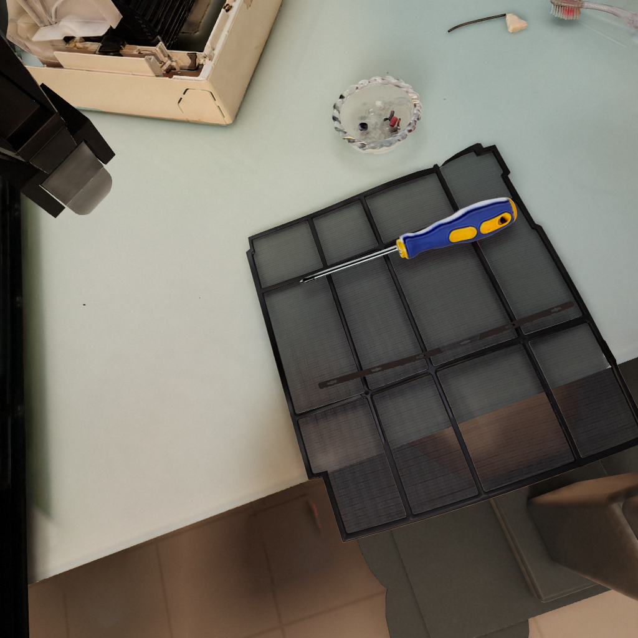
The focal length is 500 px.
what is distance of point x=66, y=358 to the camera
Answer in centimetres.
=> 52.1 cm
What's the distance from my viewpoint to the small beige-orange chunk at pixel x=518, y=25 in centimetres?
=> 53.7 cm
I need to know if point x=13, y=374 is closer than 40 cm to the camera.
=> no
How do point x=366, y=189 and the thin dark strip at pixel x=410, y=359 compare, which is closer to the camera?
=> the thin dark strip at pixel x=410, y=359
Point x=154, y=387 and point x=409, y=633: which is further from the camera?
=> point x=409, y=633
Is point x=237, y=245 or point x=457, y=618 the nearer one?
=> point x=237, y=245
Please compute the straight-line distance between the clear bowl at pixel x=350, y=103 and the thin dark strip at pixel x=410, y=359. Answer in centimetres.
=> 28.7 cm
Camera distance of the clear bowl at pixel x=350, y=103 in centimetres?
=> 52.6 cm
